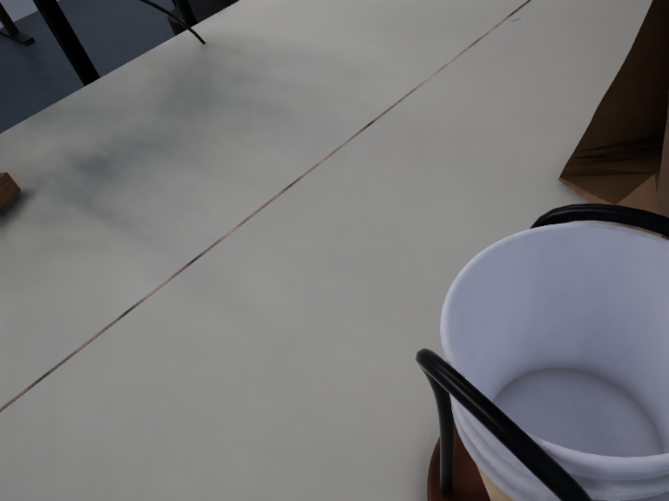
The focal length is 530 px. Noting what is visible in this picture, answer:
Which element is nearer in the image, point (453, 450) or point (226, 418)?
point (453, 450)

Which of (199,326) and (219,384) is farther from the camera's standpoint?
(199,326)

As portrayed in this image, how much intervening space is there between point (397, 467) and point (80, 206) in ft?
1.198

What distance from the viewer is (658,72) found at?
27.7cm

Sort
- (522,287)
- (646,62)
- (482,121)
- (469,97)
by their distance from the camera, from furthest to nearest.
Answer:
(469,97) → (482,121) → (646,62) → (522,287)

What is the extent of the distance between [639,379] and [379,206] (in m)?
0.224

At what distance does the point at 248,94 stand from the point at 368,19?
0.177m

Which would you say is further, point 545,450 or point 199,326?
point 199,326

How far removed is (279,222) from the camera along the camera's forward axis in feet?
1.278

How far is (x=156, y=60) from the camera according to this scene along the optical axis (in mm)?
677

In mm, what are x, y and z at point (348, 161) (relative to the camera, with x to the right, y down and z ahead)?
(11, -71, 424)

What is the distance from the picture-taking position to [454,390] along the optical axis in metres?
0.124

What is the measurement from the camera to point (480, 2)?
577 mm

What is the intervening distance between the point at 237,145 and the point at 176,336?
0.687 feet

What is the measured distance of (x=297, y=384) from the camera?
0.288m

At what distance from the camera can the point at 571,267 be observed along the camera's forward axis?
16.6cm

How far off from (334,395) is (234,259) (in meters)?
0.136

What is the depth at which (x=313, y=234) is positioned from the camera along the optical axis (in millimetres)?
371

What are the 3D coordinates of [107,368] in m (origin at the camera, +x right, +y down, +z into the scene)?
(-0.140, 0.073, 0.327)

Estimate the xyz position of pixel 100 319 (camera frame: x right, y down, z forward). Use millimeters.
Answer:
(-158, 47, 360)

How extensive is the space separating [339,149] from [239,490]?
276 millimetres

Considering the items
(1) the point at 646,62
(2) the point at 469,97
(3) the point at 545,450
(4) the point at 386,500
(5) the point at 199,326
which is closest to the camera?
(3) the point at 545,450

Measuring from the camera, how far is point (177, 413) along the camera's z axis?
292 mm
